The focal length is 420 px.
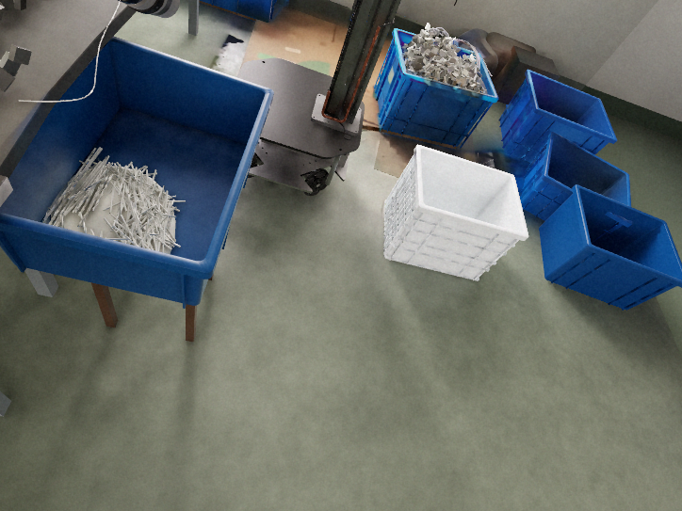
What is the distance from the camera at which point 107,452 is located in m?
1.109

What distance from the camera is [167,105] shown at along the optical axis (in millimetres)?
1091

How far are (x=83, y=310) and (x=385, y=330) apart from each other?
1.008 meters

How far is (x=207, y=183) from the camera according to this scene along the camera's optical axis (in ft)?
3.428

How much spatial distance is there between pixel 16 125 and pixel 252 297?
0.908m

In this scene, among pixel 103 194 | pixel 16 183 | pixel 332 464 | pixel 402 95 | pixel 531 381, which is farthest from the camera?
pixel 402 95

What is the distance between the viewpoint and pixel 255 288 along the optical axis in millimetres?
1511

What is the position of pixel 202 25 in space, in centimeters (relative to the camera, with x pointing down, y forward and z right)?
(-125.9, 232.0, -75.5)

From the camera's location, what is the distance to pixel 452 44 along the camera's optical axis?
2.105 metres

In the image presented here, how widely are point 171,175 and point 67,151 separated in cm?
21.4

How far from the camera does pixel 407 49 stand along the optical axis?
2.058 metres

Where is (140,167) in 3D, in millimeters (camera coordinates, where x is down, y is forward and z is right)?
(-212, 1013, -481)

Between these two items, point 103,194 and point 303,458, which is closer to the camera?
point 103,194

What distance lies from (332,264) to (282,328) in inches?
13.93

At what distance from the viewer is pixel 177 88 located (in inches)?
41.38

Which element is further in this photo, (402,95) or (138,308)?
(402,95)

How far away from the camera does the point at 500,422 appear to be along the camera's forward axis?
58.99 inches

